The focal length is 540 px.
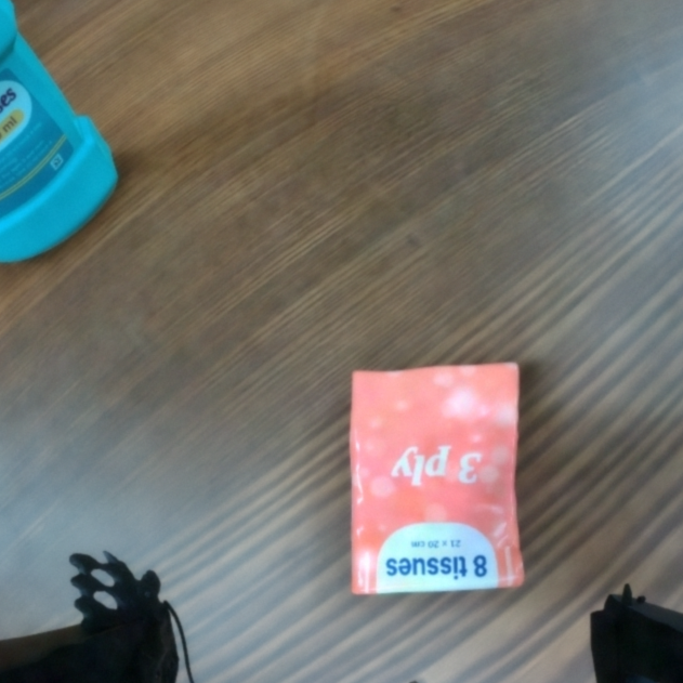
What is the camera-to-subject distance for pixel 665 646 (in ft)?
0.183

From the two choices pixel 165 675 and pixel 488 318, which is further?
pixel 488 318

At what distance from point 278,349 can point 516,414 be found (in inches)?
3.64

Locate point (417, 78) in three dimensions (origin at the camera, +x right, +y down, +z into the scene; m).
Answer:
(0.034, -0.124, 0.233)

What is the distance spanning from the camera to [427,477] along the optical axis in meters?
0.168

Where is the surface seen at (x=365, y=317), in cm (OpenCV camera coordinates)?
(0.9, -0.9, 20.7)

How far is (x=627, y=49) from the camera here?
0.231 metres

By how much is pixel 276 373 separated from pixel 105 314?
81 millimetres

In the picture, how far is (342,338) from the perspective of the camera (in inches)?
8.11

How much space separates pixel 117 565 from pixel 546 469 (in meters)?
0.156

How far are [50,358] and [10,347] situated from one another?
0.026 metres

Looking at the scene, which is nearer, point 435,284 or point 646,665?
point 646,665

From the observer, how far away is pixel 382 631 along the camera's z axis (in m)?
0.178

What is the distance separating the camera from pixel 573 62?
0.231 metres

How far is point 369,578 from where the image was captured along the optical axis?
0.158 meters

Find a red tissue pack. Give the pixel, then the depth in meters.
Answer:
[446,529], 0.162 meters

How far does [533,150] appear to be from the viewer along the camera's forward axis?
0.219m

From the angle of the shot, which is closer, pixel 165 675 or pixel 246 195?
pixel 165 675
